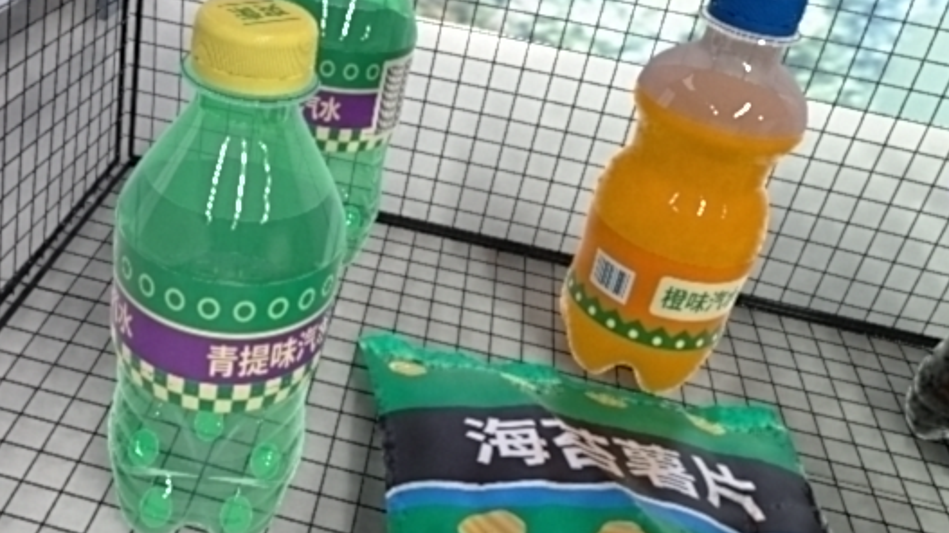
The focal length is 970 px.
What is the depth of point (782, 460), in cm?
32.1
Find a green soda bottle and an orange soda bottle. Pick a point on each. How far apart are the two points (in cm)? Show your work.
Green soda bottle: pixel (238, 271), depth ≈ 22.2 cm
Orange soda bottle: pixel (645, 249), depth ≈ 33.3 cm
Gap across the image ≈ 12.9 cm
Depth gap = 33.3 − 22.2 = 11.1 cm
Total distance = √(gap across the image² + depth gap²) = √(12.9² + 11.1²) = 17.0 cm
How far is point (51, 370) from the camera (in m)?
0.331
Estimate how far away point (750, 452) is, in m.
0.318
